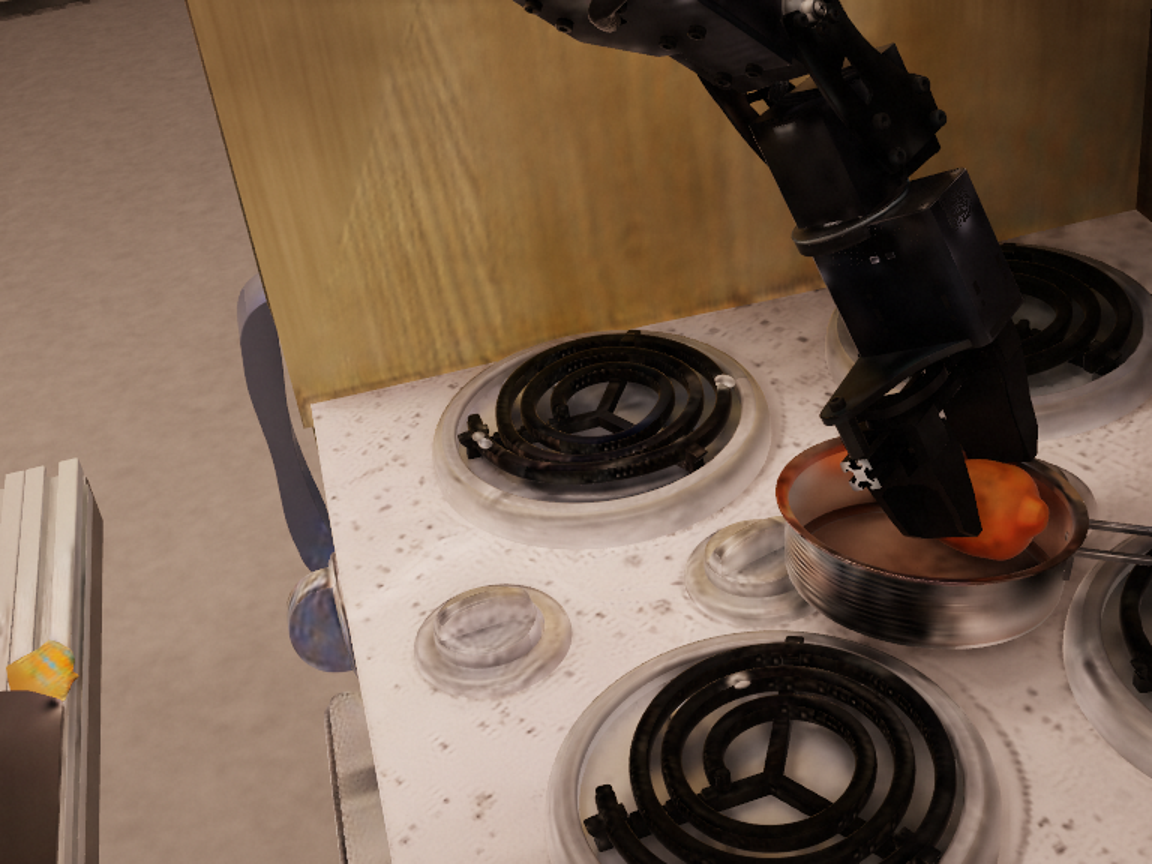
Can you estimate how wide the stove knob at (501, 627) actually is in mm? Digits only.

35

Which is nearer in depth, the stove knob at (501, 627) or the panel knob at (314, 611)?

stove knob

